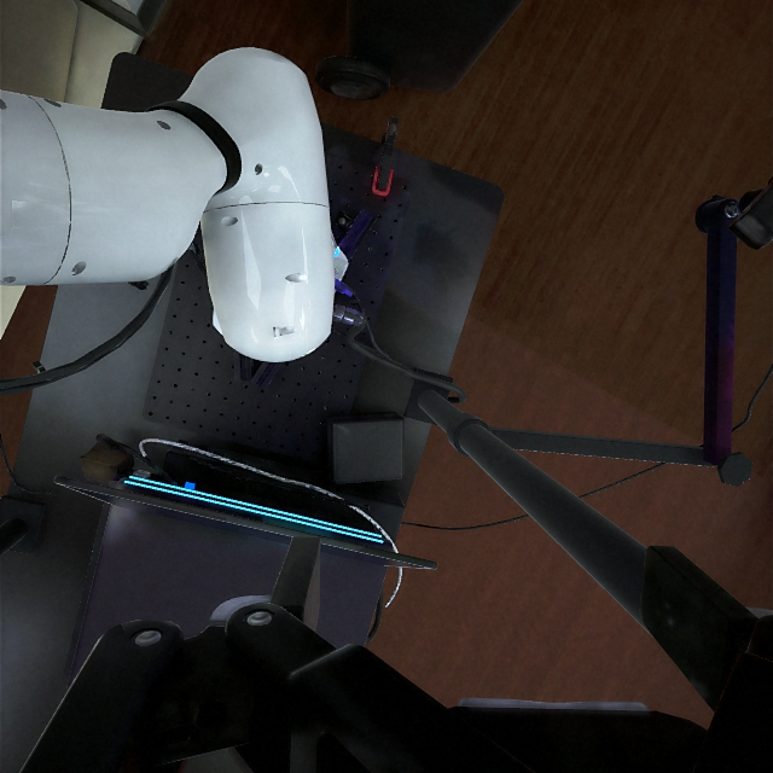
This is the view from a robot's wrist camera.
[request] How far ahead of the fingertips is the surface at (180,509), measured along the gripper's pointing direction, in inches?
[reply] Approx. 14.3 in.
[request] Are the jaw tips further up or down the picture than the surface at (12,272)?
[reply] Down.
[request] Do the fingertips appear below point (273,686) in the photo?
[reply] No.
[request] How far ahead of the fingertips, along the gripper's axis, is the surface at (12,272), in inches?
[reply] Approx. 7.1 in.
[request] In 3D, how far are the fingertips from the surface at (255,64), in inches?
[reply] Approx. 16.6 in.
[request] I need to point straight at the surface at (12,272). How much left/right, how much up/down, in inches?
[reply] 9.1 in left, 3.4 in up.
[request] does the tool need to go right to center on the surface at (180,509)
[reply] No.
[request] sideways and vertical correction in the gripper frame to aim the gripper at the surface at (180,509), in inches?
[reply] 8.2 in left, 4.9 in down.
